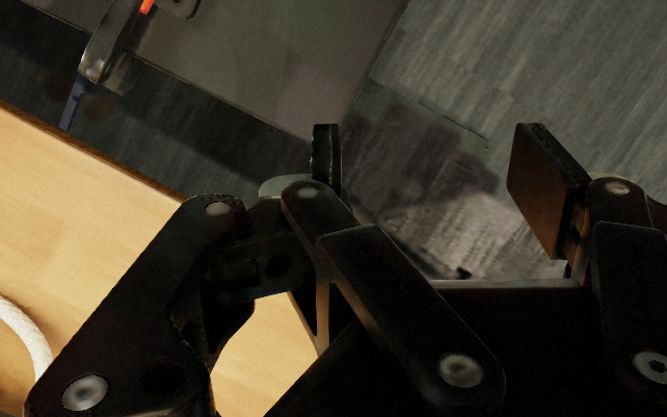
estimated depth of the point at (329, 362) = 8 centimeters
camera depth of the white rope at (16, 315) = 54 centimeters
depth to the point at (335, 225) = 11 centimeters
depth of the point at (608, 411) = 8 centimeters
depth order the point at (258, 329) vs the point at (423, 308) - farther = the point at (258, 329)
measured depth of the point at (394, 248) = 10 centimeters
